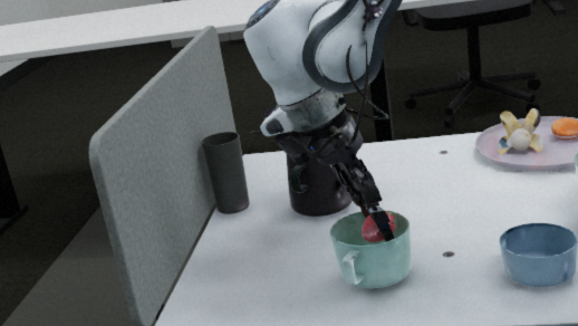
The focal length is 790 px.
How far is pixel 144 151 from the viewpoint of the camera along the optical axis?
4.124 ft

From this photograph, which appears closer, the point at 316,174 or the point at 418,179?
the point at 316,174

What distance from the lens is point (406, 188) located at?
155.5 centimetres

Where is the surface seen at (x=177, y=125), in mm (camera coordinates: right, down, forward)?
(-203, -68, 1436)

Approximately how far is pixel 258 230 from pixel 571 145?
66.6cm

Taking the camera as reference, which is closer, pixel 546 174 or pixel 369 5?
pixel 369 5

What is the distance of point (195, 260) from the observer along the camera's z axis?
1402mm

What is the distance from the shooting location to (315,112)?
3.652ft

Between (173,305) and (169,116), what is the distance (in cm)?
33.7

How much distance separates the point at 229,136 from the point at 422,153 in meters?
0.432

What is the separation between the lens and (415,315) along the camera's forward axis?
1.137 metres

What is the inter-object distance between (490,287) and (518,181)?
1.268 ft

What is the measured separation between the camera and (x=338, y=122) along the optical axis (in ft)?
3.724

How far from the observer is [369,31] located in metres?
0.980

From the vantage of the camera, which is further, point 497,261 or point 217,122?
point 217,122

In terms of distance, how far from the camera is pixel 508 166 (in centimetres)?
155.5

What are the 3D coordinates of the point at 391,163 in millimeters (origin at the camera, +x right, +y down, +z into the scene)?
(218, 1, 1685)
